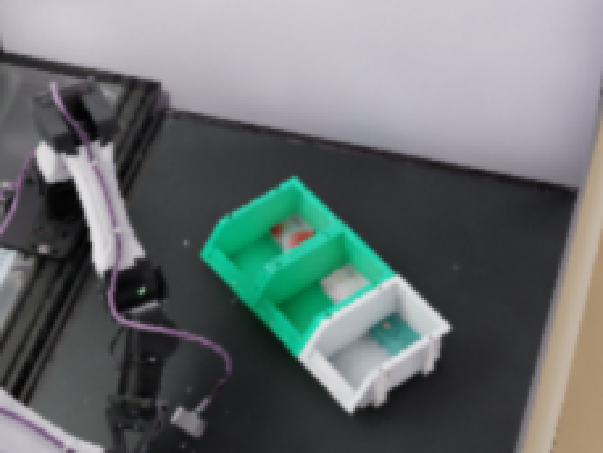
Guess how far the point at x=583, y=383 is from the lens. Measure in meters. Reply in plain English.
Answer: 3.23 meters or so.
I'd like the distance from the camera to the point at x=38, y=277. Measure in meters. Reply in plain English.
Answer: 2.42 meters.
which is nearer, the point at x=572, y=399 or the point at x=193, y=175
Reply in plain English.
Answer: It's the point at x=193, y=175.
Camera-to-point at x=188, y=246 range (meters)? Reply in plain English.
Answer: Close to 2.44 meters.
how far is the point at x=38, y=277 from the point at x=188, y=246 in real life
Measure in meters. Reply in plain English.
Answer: I get 0.23 meters.
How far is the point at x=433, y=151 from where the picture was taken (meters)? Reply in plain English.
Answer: Somewhere near 2.61 meters.
